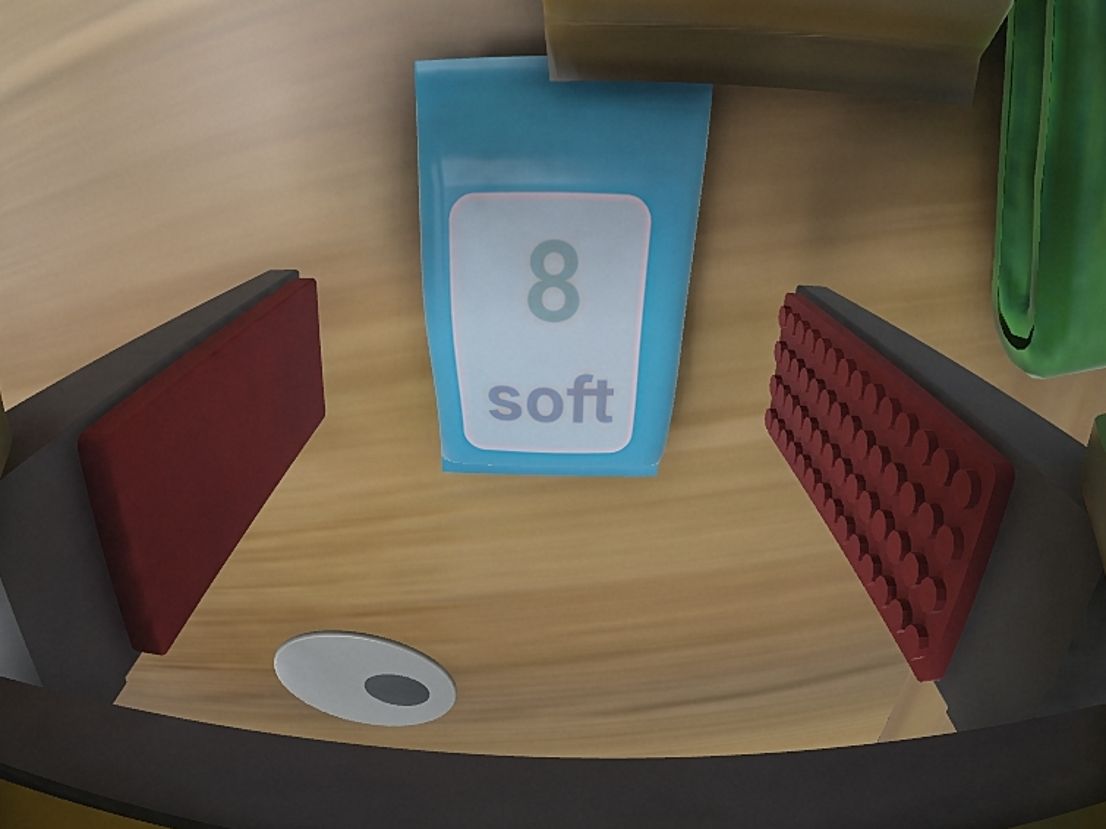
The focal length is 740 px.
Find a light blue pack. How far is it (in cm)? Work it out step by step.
Position in the image: (542, 303)
Edge pixels: (422, 265), (691, 265)
Apparent size = 691 − 422 = 269 px
Real size ≈ 4.7 cm
Distance from the camera = focal length × real size / apparent size = 740 × 4.7 / 269 = 12.9 cm
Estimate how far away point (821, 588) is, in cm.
20.5
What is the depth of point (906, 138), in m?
0.122
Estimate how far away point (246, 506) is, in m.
0.078
